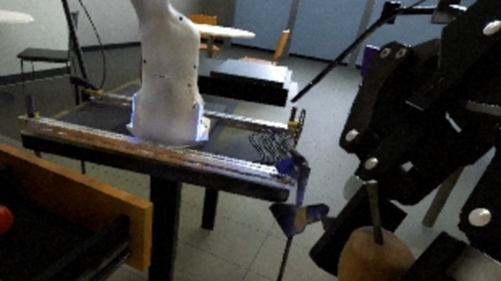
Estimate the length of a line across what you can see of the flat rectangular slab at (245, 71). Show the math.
Actual size ~ 23.7 cm
Edge pixels: (216, 67), (285, 77)
Apparent size = sqrt((285 - 216)**2 + (77 - 67)**2) = 70 px
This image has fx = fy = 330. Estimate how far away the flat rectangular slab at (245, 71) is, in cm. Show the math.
Distance = focal length * actual size / apparent size = 330 * 23.7 / 70 = 111.7 cm
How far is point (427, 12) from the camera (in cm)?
76.4
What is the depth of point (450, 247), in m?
0.092
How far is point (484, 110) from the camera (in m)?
0.102
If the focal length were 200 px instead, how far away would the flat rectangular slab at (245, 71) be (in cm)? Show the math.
Distance = focal length * actual size / apparent size = 200 * 23.7 / 70 = 67.7 cm
